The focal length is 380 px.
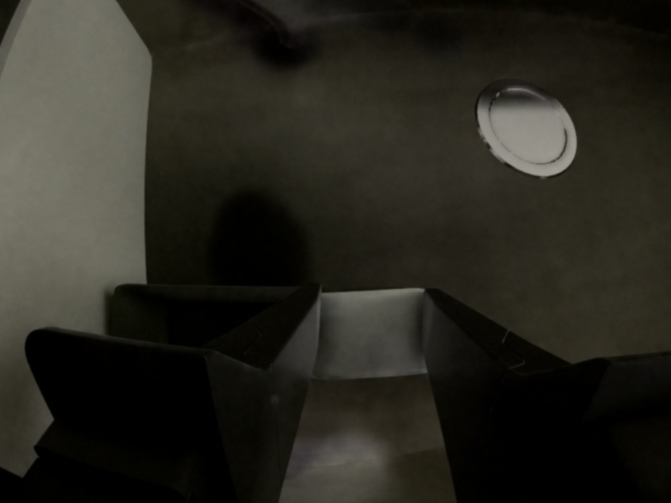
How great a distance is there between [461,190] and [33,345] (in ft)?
1.00

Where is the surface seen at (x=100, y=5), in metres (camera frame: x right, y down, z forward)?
(-0.195, -0.210, 0.231)

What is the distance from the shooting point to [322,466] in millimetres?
254

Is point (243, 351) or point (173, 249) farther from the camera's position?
point (173, 249)

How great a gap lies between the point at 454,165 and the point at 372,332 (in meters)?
0.24

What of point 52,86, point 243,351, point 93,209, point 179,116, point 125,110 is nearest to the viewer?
point 243,351

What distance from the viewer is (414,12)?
342 millimetres

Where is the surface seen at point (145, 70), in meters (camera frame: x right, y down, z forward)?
(-0.192, -0.186, 0.325)

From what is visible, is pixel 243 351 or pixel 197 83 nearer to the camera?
pixel 243 351

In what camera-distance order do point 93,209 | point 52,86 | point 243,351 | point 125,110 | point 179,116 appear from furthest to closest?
point 179,116
point 125,110
point 93,209
point 52,86
point 243,351

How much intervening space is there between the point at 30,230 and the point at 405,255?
0.25m

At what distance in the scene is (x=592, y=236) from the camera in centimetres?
28.9

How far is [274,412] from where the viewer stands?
6.2cm

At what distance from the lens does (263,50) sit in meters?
0.34

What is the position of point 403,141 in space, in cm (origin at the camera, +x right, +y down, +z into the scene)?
(5.8, -9.4, 31.1)

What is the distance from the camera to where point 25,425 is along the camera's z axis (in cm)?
12.6

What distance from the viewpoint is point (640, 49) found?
13.34 inches

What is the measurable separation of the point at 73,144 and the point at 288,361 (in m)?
0.23

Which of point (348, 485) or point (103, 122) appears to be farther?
point (103, 122)

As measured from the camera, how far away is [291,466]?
0.26 metres

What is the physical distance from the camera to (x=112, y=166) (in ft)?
0.84

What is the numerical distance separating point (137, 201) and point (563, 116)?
1.323 ft

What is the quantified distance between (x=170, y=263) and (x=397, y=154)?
209 mm
